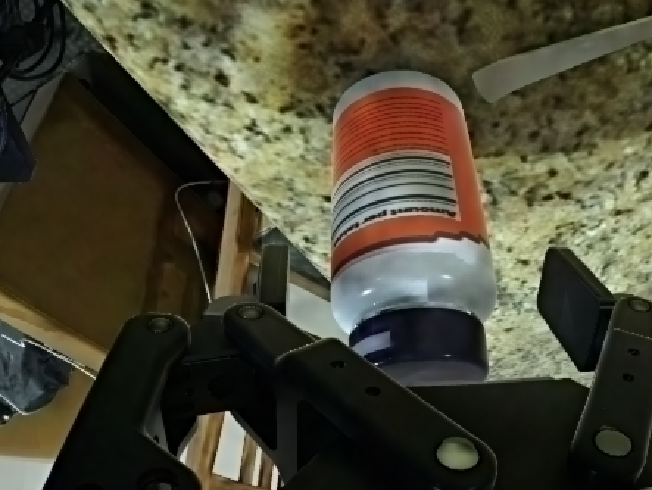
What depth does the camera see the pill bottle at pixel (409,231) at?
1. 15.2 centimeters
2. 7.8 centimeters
1. 15.2 centimeters
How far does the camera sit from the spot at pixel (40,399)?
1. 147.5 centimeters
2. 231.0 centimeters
1. 147.5 centimeters
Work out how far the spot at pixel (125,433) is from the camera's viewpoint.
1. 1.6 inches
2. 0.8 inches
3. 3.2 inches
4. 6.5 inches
3. 3.2 inches
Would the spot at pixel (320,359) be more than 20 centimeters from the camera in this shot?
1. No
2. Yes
1. No
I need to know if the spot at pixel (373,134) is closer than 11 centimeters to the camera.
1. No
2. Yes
1. No
